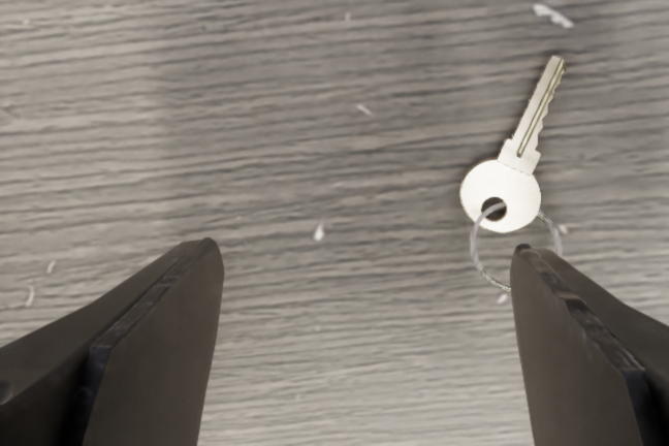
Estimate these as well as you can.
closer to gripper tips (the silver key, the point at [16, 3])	silver key
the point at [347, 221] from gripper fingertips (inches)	2
